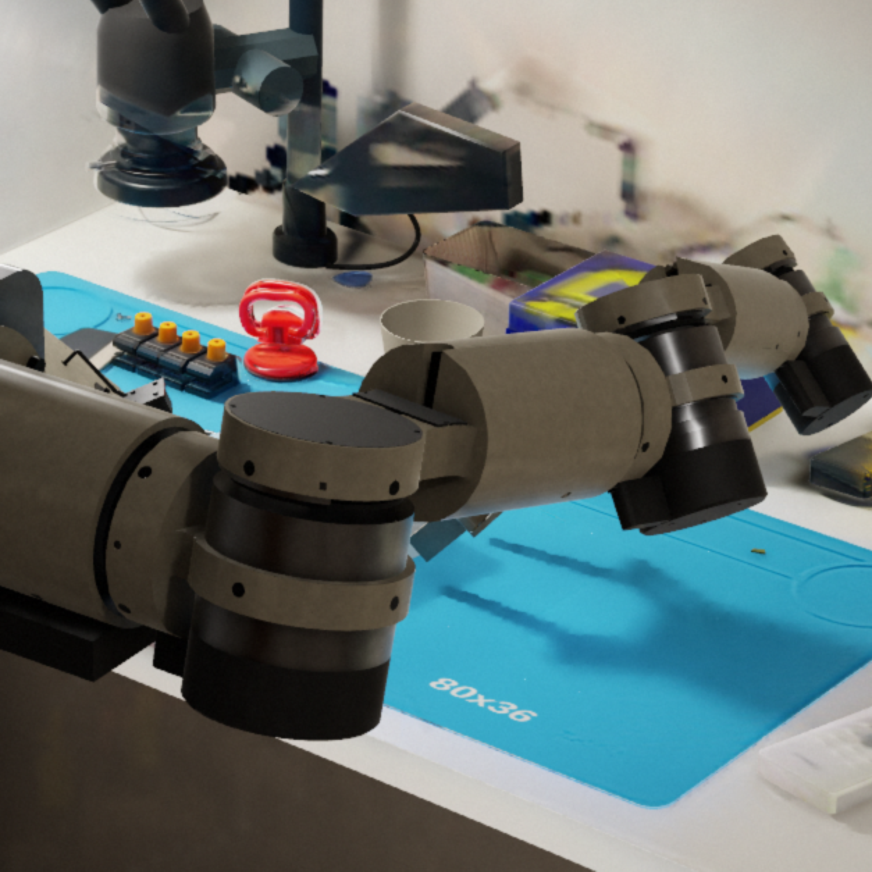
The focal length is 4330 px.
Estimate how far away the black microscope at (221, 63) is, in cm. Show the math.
Real size ≈ 17.7 cm
Edges: (96, 68), (322, 60)
Apparent size = √((322 - 96)² + (68 - 60)²) = 226 px
Depth = focal length × real size / apparent size = 4330 × 17.7 / 226 = 339.1 cm
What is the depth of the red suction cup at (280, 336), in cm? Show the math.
Real size ≈ 7.7 cm
Edges: (280, 279), (280, 383)
Apparent size = 383 - 279 = 104 px
Depth = focal length × real size / apparent size = 4330 × 7.7 / 104 = 320.6 cm
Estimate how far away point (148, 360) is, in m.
3.176
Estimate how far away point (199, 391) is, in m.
3.153
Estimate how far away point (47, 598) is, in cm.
234.9
